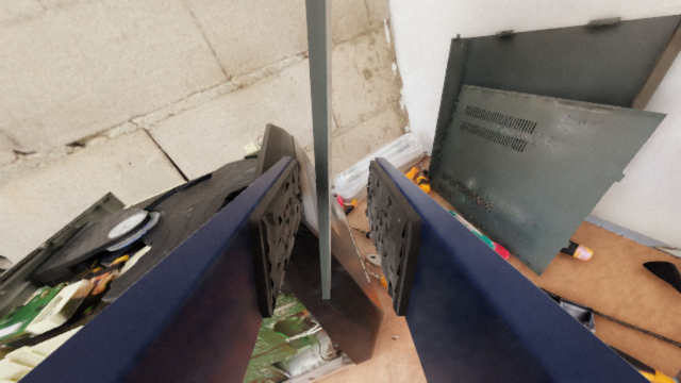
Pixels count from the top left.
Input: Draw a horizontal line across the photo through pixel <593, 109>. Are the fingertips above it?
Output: No.
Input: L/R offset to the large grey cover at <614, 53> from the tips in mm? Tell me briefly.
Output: Roughly 359 millimetres to the right for the large grey cover at <614, 53>.
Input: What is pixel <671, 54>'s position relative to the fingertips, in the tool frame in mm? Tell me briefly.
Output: Approximately 364 millimetres to the right, 83 millimetres up and 179 millimetres forward.
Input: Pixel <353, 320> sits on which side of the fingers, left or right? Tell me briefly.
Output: I'm going with right.
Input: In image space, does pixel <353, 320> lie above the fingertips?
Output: No.
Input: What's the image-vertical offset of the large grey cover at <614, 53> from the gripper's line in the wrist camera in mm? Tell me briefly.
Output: Nudge it 94 millimetres up.
